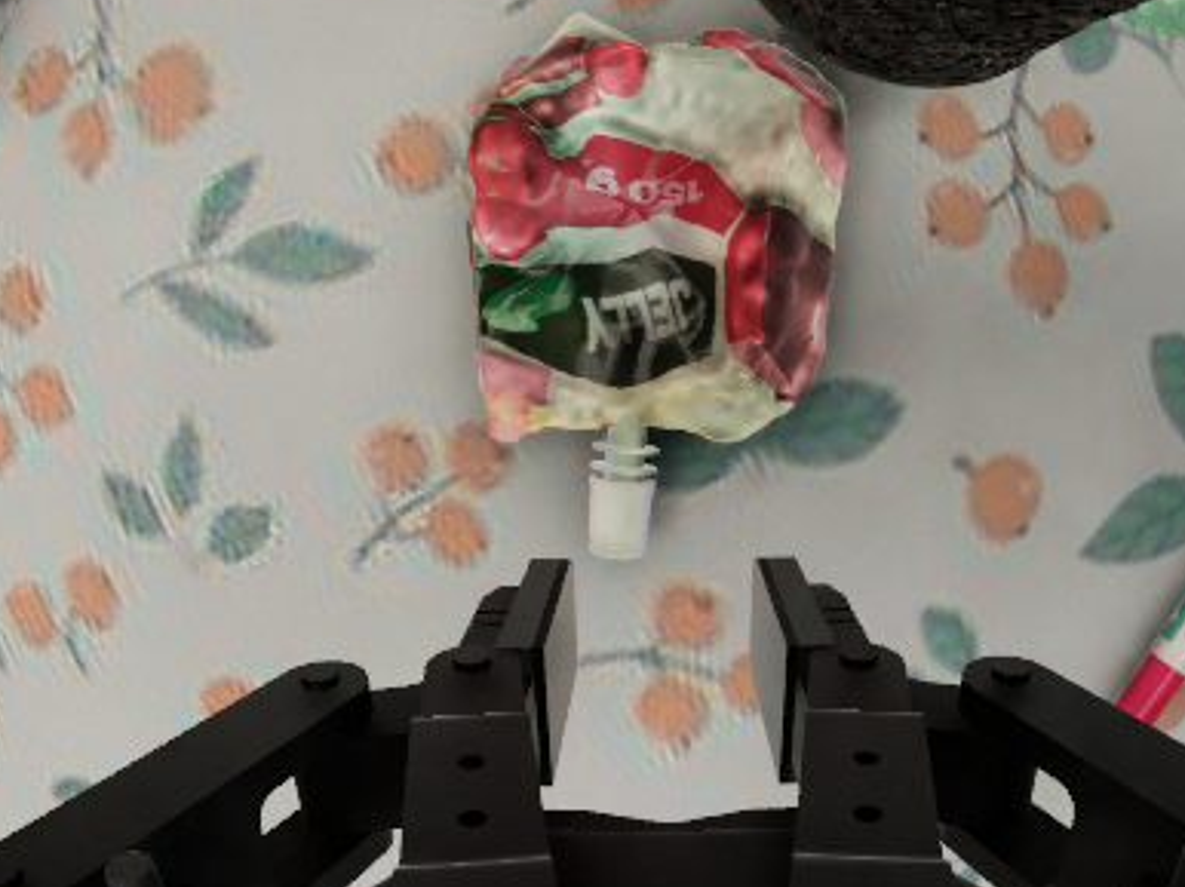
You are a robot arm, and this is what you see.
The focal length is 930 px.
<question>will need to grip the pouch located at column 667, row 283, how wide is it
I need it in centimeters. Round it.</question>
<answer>9 cm.</answer>
